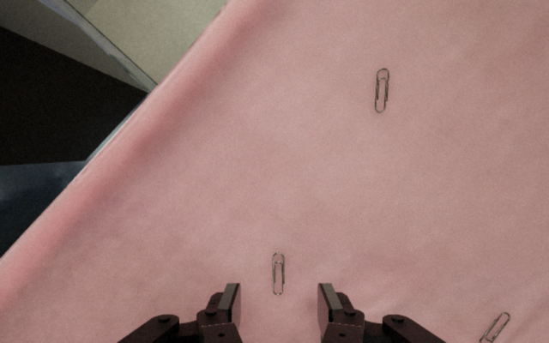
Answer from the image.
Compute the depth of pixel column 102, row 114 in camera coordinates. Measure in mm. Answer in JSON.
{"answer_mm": 505}
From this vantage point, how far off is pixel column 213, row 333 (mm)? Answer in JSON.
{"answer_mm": 135}
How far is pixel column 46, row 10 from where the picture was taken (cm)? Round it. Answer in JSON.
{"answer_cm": 46}
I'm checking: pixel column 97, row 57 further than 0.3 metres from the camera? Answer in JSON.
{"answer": true}
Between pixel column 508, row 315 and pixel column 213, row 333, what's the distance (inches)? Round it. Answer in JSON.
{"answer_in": 8}
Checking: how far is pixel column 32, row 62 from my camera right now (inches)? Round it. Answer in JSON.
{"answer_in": 13}
